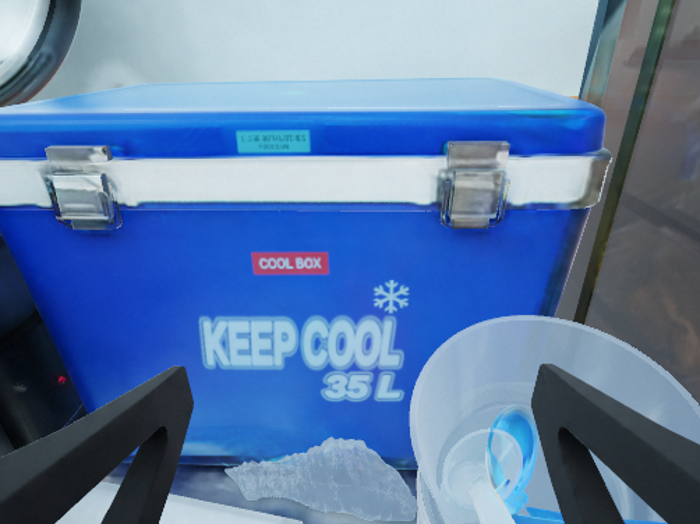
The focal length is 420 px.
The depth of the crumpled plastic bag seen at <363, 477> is 416 mm.
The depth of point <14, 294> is 401 mm.
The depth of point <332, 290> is 363 mm.
